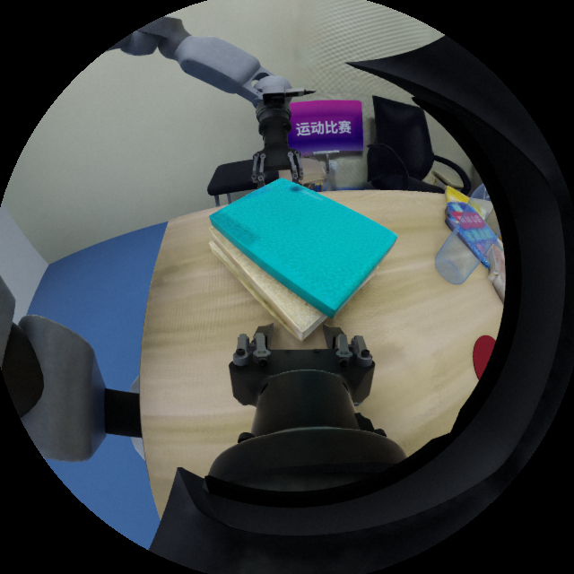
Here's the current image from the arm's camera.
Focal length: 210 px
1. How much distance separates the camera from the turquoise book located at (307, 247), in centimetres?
about 19.9 centimetres
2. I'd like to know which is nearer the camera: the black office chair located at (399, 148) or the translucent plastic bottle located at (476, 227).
the translucent plastic bottle
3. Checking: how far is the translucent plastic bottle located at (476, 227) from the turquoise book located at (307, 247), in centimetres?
about 24.9 centimetres
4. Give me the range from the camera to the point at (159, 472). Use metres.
about 0.134 metres
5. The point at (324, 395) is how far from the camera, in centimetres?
about 7.2 centimetres
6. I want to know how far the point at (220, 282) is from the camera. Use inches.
about 11.3 inches
